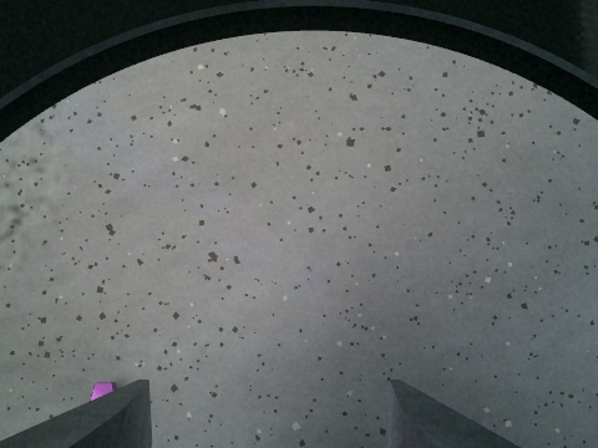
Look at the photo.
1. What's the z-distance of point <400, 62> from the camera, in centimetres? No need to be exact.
23
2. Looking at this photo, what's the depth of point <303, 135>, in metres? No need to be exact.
0.23
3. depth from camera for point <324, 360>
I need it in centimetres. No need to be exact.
22
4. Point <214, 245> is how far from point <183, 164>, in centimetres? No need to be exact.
3
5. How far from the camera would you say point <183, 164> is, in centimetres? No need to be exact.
23
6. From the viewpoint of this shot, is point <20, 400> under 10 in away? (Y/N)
Y
